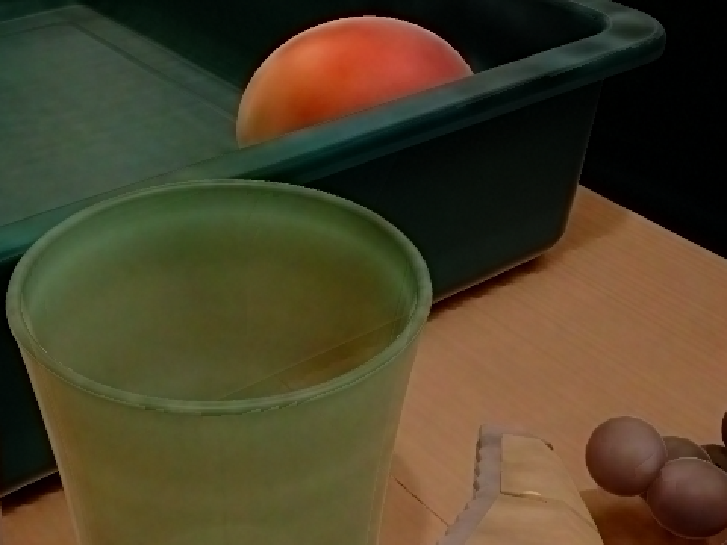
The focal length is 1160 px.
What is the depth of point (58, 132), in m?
0.43
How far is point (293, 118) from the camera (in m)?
0.32
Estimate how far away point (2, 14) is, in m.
0.53
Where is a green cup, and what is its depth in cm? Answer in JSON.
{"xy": [187, 315], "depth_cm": 23.0}
